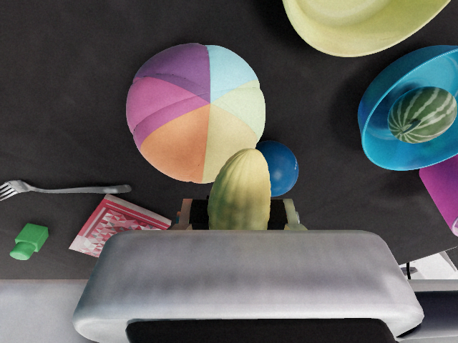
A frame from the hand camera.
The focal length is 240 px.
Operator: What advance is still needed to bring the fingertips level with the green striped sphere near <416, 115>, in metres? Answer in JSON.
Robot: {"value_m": 0.099}
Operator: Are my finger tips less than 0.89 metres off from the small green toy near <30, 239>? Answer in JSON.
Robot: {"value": true}
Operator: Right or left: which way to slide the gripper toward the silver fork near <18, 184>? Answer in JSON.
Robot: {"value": "left"}
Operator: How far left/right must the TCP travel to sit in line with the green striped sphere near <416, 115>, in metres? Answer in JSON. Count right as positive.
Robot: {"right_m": 0.156}
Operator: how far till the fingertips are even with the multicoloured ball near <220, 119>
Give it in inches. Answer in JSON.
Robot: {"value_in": 1.9}
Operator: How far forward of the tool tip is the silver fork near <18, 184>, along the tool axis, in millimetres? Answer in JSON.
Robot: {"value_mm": 144}
